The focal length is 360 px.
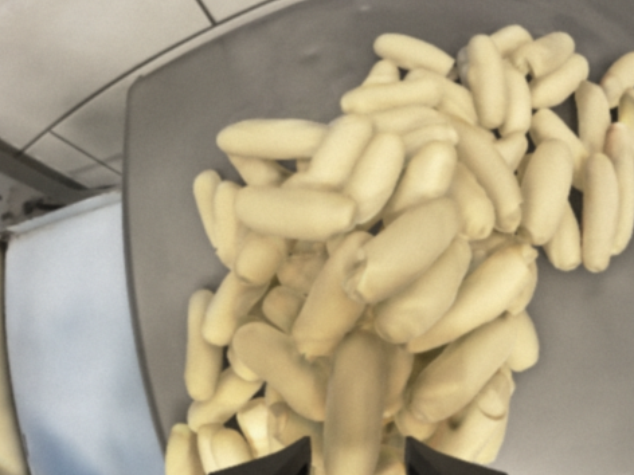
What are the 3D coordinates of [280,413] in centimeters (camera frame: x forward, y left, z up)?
(19.2, 2.3, -10.1)

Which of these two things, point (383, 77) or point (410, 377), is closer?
point (410, 377)

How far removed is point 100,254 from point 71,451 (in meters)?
0.232

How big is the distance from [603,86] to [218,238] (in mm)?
343

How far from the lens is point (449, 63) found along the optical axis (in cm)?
26.3

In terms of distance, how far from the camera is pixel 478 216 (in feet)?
0.623

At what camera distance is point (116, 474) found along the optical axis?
11.54 inches

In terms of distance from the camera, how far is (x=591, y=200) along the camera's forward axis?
0.629 feet

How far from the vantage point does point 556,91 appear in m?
0.230

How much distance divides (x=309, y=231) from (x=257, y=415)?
142mm

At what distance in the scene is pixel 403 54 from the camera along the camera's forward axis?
0.275m

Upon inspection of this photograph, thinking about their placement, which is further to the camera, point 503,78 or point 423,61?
point 423,61

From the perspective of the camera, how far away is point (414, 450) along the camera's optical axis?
127 millimetres

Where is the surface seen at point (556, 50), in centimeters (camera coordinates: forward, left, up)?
(21.6, -18.6, 14.8)

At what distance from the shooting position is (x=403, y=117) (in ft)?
0.762

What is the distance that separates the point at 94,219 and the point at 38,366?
194mm

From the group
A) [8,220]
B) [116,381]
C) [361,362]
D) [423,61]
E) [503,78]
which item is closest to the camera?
[361,362]

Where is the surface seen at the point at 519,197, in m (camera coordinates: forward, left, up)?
(0.197, -0.123, 0.024)

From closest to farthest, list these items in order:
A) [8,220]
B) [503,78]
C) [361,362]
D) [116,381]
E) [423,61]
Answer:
1. [361,362]
2. [503,78]
3. [423,61]
4. [116,381]
5. [8,220]

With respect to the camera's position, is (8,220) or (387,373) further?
(8,220)

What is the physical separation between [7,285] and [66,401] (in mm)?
179

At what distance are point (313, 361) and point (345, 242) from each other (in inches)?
2.64

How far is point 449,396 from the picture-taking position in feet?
0.534
